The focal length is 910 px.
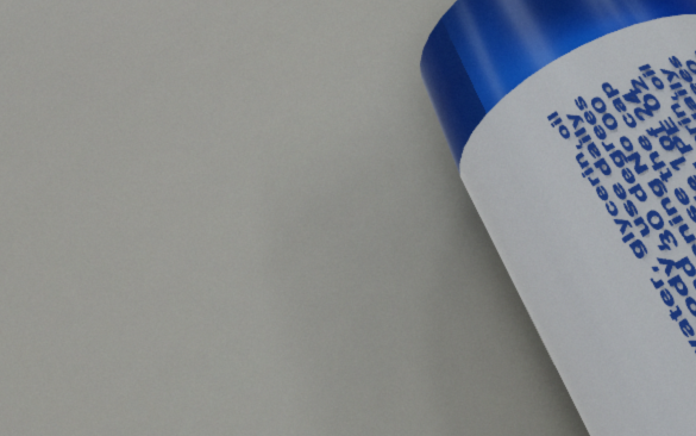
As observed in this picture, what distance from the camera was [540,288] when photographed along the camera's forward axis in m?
0.108

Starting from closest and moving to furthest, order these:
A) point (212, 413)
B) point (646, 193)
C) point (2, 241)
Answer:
1. point (646, 193)
2. point (212, 413)
3. point (2, 241)

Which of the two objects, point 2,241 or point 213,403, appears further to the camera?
point 2,241

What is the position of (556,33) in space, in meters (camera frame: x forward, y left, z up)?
(0.116, -0.027, 0.024)

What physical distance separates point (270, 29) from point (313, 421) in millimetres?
82

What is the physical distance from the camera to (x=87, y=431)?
0.479ft

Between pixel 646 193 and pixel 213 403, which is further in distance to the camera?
pixel 213 403

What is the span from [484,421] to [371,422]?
0.054 ft

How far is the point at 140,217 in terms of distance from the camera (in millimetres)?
166

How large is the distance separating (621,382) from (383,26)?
3.82 inches

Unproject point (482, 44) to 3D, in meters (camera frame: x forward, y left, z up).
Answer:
(0.122, -0.018, 0.024)

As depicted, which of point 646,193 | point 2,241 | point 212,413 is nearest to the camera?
point 646,193

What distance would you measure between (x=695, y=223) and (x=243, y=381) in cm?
7.5

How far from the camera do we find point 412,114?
159mm

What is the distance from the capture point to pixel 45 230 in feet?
0.560

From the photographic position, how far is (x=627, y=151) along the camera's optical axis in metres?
0.103

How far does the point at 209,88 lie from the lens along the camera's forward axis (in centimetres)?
17.8

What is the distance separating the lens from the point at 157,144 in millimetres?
174

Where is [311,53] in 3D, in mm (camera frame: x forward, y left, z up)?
(175, 7, 32)

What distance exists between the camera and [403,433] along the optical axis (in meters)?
0.130

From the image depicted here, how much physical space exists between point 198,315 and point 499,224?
0.190 feet
